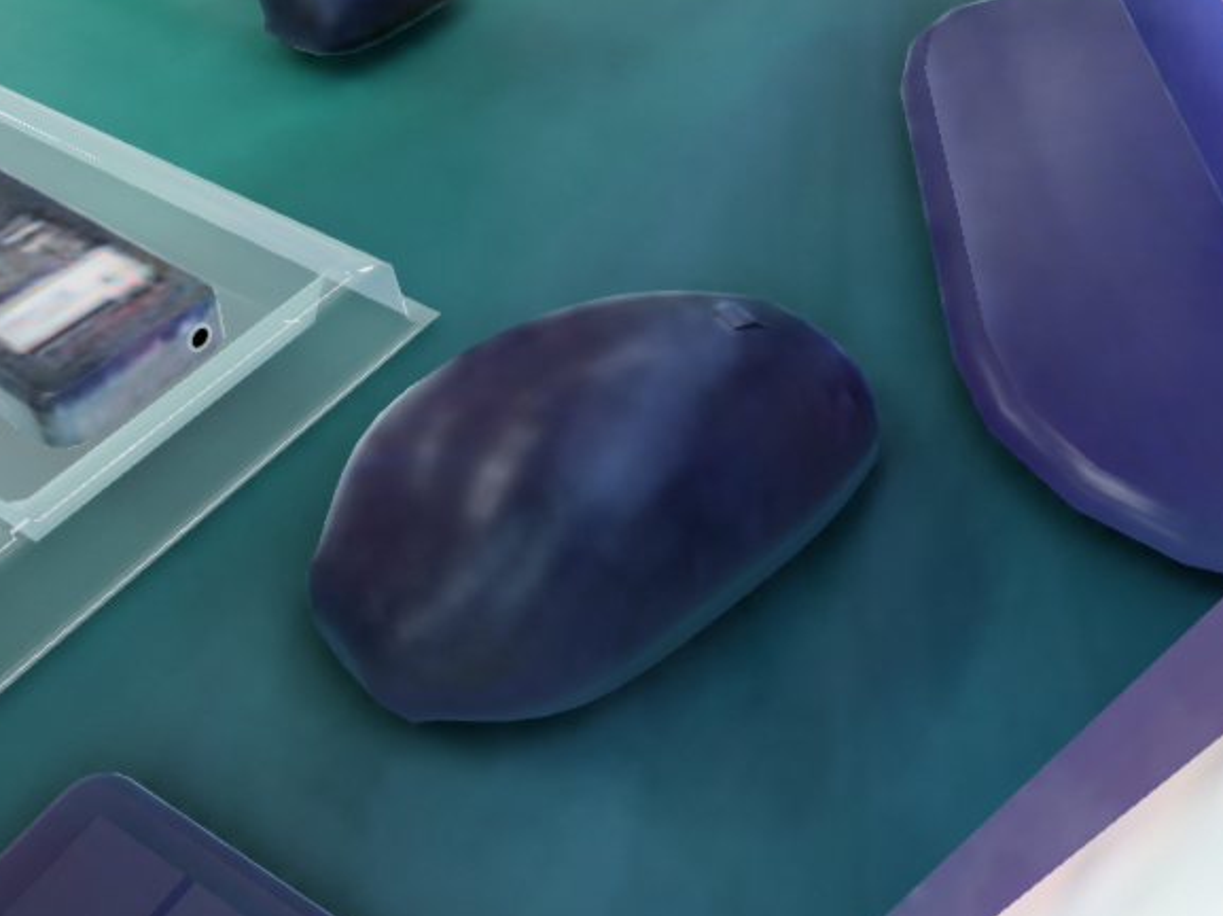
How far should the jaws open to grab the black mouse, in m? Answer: 0.061
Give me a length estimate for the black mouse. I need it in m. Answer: 0.109
